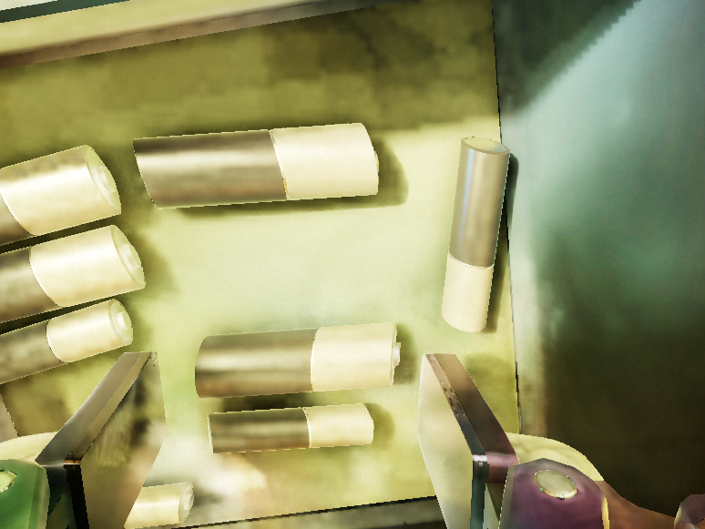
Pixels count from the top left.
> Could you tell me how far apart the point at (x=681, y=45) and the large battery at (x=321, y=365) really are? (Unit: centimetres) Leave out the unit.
8.7
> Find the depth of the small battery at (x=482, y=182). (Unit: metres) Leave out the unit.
0.110
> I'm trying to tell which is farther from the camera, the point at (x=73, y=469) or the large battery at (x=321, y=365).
large battery at (x=321, y=365)
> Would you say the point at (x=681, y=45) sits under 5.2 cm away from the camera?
nope
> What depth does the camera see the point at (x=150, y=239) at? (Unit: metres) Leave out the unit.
0.119
